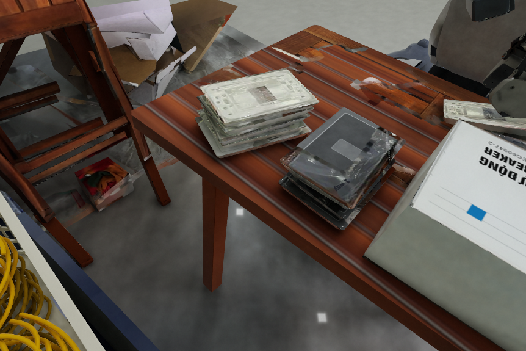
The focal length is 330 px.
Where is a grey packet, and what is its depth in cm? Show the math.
Position in the image: (367, 148)
Edge pixels: (315, 130), (376, 178)
Span in pixels = sqrt((376 - 315)^2 + (178 - 130)^2) = 78 px
Physical span: about 8.8 cm
Depth = focal length * physical span / span in pixels = 330 * 8.8 / 78 = 37.2 cm
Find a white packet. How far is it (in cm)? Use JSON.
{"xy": [230, 99], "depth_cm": 38.4}
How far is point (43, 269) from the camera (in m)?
0.396
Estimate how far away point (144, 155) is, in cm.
91.4
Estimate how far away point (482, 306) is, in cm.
27.3
